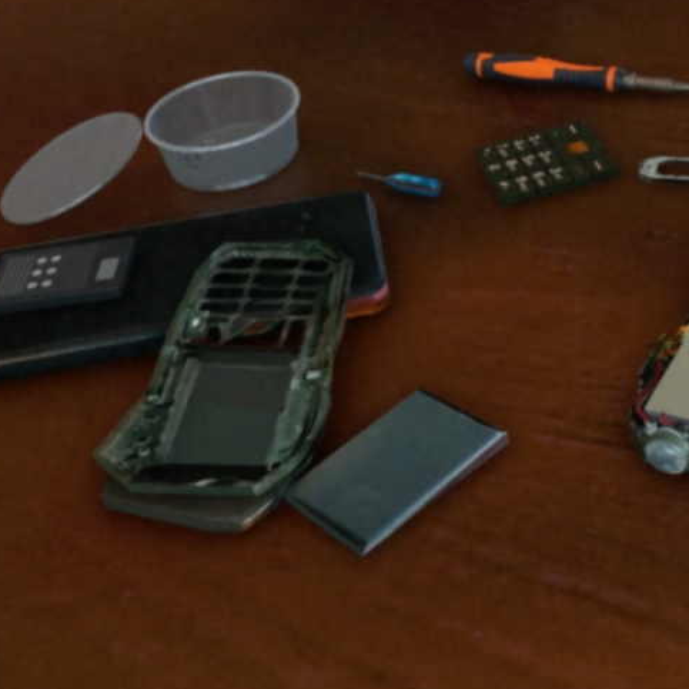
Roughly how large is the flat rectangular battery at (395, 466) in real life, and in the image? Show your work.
True size ≈ 6.4 cm
Opposite edges: (319, 526), (466, 412)
Size in the image = sqrt((466 - 319)^2 + (526 - 412)^2) = 186 px
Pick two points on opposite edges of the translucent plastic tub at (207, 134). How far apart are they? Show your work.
True size ≈ 6.2 cm
Opposite edges: (157, 145), (296, 117)
Size in the image = sqrt((296 - 157)^2 + (145 - 117)^2) = 142 px
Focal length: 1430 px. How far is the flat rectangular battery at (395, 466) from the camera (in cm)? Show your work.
Depth = focal length * true size / size in the image = 1430 * 6.4 / 186 = 49.2 cm
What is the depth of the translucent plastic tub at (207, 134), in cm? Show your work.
Depth = focal length * true size / size in the image = 1430 * 6.2 / 142 = 62.4 cm
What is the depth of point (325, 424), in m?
0.48
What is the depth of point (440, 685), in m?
0.40
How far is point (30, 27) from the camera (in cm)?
82.3
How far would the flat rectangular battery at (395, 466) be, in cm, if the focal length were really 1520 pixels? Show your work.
Depth = focal length * true size / size in the image = 1520 * 6.4 / 186 = 52.3 cm
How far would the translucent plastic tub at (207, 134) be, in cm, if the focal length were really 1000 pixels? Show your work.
Depth = focal length * true size / size in the image = 1000 * 6.2 / 142 = 43.7 cm
